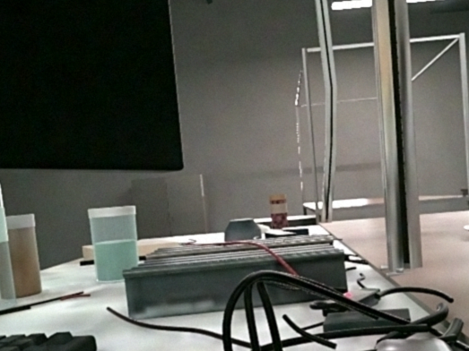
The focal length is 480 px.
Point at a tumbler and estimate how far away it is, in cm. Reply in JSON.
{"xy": [120, 221], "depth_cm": 81.3}
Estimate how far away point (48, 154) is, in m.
0.129
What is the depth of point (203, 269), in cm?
52.3
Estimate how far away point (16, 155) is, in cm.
12.0
